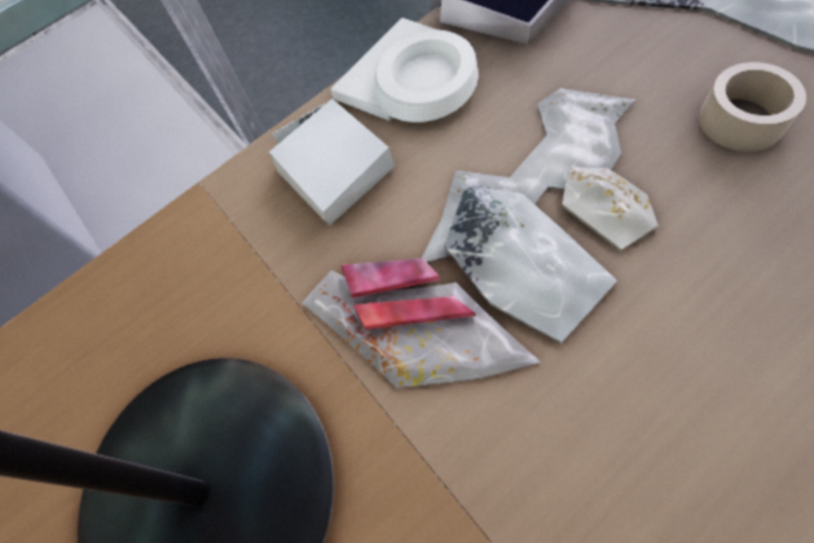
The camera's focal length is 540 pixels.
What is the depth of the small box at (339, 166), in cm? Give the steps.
Physical size ≈ 10.5 cm
Edges: (295, 120), (365, 193)
Apparent size = sqrt((365 - 295)^2 + (193 - 120)^2) = 101 px
Distance = focal length * physical size / apparent size = 540 * 10.5 / 101 = 56.1 cm
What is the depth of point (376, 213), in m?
0.518
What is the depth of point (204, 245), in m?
0.530
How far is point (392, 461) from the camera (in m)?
0.410
